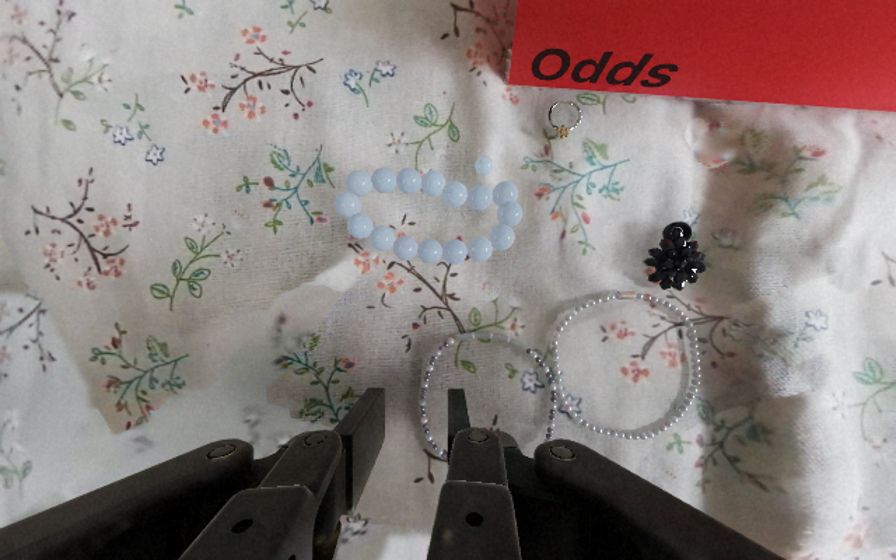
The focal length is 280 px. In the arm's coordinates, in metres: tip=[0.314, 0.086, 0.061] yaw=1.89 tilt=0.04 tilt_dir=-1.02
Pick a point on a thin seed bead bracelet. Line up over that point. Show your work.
Thin seed bead bracelet: pixel (438, 452)
Going straight down, the gripper lands at: (420, 403)
Error right in the image: about 0.008 m
Error up in the image: about -0.021 m
Image right, in the arm's axes = (cos(yaw), sin(yaw)) = (cos(1.89), sin(1.89)) = (-0.314, 0.949)
Image up, in the arm's axes = (-sin(yaw), cos(yaw)) = (-0.949, -0.314)
Move = error right * image right + error up * image up = 0.008 * (-0.314, 0.949) + (-0.021) * (-0.949, -0.314) = (0.017, 0.014) m
Goal = tip + move = (0.314, 0.086) + (0.017, 0.014) = (0.331, 0.100) m
Distance to move = sqrt(0.017^2 + 0.014^2) = 0.022 m
Lined up before the move (within 0.02 m)? 0.022 >= 0.02, so no
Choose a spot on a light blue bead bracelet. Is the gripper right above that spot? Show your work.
Light blue bead bracelet: pixel (361, 223)
Going straight down, the gripper lands at: (420, 403)
Error right in the image: about -0.025 m
Error up in the image: about 0.078 m
Image right, in the arm's axes = (cos(yaw), sin(yaw)) = (cos(1.89), sin(1.89)) = (-0.314, 0.949)
Image up, in the arm's axes = (-sin(yaw), cos(yaw)) = (-0.949, -0.314)
Move = error right * image right + error up * image up = -0.025 * (-0.314, 0.949) + 0.078 * (-0.949, -0.314) = (-0.066, -0.048) m
Goal = tip + move = (0.314, 0.086) + (-0.066, -0.048) = (0.248, 0.038) m
Distance to move = sqrt((-0.066)^2 + (-0.048)^2) = 0.082 m
Lined up (within 0.02 m)? 0.082 >= 0.02, so no
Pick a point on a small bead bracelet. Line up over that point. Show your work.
Small bead bracelet: pixel (574, 311)
Going straight down, the gripper lands at: (420, 403)
Error right in the image: about 0.066 m
Error up in the image: about 0.040 m
Image right, in the arm's axes = (cos(yaw), sin(yaw)) = (cos(1.89), sin(1.89)) = (-0.314, 0.949)
Image up, in the arm's axes = (-sin(yaw), cos(yaw)) = (-0.949, -0.314)
Move = error right * image right + error up * image up = 0.066 * (-0.314, 0.949) + 0.040 * (-0.949, -0.314) = (-0.059, 0.050) m
Goal = tip + move = (0.314, 0.086) + (-0.059, 0.050) = (0.255, 0.136) m
Distance to move = sqrt((-0.059)^2 + 0.050^2) = 0.077 m
Lined up before the move (within 0.02 m)? 0.077 >= 0.02, so no
